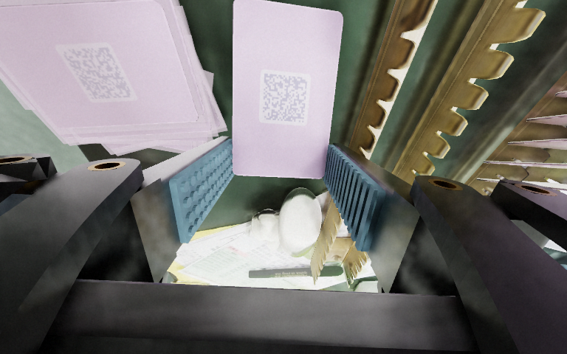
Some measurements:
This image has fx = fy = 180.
**Question:** Depth check: is the dark marker at (273, 273) in front of the wooden slotted rack at (509, 27) from the camera's point of view?
[a] Yes
[b] No
**Answer:** [b]

**Question:** How much distance separates the camera from the purple card at (300, 96)?
[a] 0.098 m
[b] 0.063 m
**Answer:** [a]

**Question:** Let me know the depth of point (268, 155).
[a] 0.069 m
[b] 0.234 m
[c] 0.156 m
[d] 0.104 m
**Answer:** [d]

